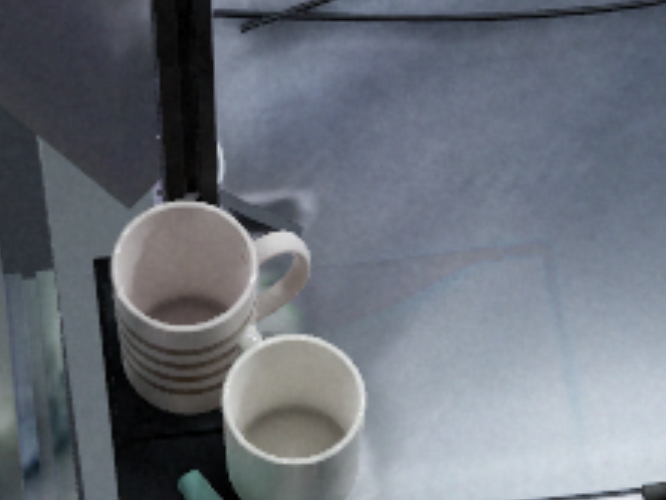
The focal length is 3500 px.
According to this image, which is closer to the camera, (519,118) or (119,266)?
(119,266)

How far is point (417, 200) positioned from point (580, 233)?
0.317 feet

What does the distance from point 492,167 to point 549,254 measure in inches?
2.58

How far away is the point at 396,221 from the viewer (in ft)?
6.69

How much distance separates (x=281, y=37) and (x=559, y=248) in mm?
214

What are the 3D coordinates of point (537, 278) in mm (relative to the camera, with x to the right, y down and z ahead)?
(118, 17, 2024)

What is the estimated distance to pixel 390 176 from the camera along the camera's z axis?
205.3 cm

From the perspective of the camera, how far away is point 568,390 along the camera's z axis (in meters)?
1.99

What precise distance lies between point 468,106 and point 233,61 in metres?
0.14

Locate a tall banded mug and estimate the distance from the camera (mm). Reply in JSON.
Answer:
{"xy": [161, 317], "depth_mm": 1998}

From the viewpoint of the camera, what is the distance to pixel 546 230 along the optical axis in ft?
6.69

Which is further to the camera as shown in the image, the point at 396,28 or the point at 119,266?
the point at 396,28

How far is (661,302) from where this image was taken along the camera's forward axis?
201.9 cm

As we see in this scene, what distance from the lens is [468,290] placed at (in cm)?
202.0

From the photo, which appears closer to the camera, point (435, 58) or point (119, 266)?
point (119, 266)

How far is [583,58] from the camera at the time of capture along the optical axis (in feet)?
6.86

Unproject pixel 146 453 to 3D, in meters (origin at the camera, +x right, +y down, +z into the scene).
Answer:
(-0.106, 0.115, 1.976)

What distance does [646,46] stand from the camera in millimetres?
2094

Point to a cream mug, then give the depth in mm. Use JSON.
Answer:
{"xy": [272, 423], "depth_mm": 1974}
